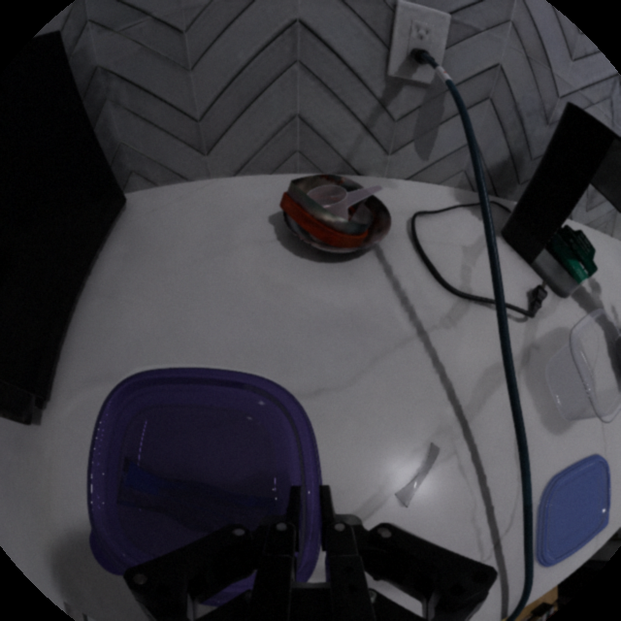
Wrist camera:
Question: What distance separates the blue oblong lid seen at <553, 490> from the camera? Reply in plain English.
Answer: Measured from the camera, the blue oblong lid seen at <553, 490> is 147 mm away.

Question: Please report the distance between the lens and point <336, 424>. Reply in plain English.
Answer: The estimated depth of point <336, 424> from the camera is 208 mm.

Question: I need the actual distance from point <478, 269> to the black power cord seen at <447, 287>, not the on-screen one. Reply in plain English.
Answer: The segment joining point <478, 269> and the black power cord seen at <447, 287> has a length of 76 mm.

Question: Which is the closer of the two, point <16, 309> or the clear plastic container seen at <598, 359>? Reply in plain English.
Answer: Of point <16, 309> and the clear plastic container seen at <598, 359>, nearest the camera position is point <16, 309>.

